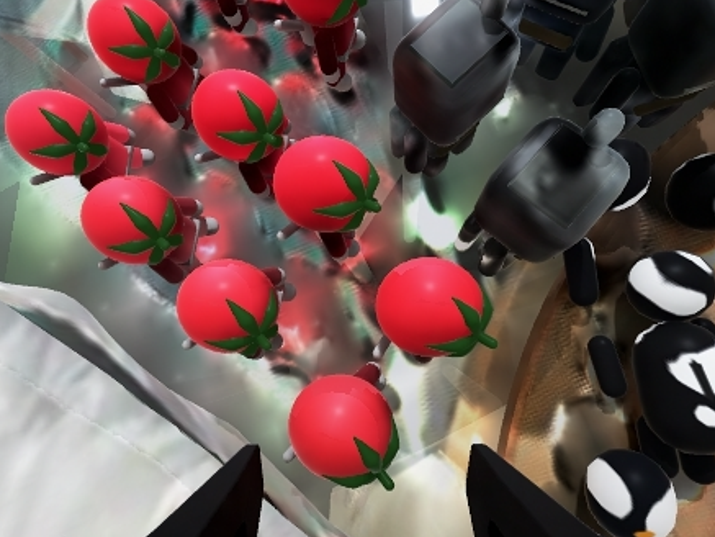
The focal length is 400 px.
- How far away from the viewer does the black figurine seen at x=683, y=370 sit?
a. 0.098 m b. 0.210 m
- a. 0.098 m
- The tomato-headed figurine seen at x=130, y=22 and the spot at pixel x=321, y=395: which is further from the camera?
a. the tomato-headed figurine seen at x=130, y=22 b. the spot at pixel x=321, y=395
- a. the tomato-headed figurine seen at x=130, y=22
- Depth to the spot at pixel x=7, y=428, please.
a. 0.123 m b. 0.182 m c. 0.084 m
- a. 0.123 m
- Report the depth value at the spot at pixel x=69, y=359.
a. 0.135 m b. 0.073 m
- a. 0.135 m
- Camera-to-spot at pixel x=656, y=406 range?
a. 0.102 m b. 0.221 m c. 0.047 m
- a. 0.102 m
- How far from the camera would you say the spot at pixel x=629, y=493 is?
a. 0.196 m b. 0.096 m
- b. 0.096 m
- Distance of the spot at pixel x=244, y=82 from the lens?
a. 0.111 m b. 0.076 m c. 0.160 m
- a. 0.111 m
- Give the 3D distance separating the spot at pixel x=244, y=82 and the black figurine seen at x=683, y=370.
a. 0.447 m b. 0.073 m c. 0.245 m d. 0.134 m
- d. 0.134 m
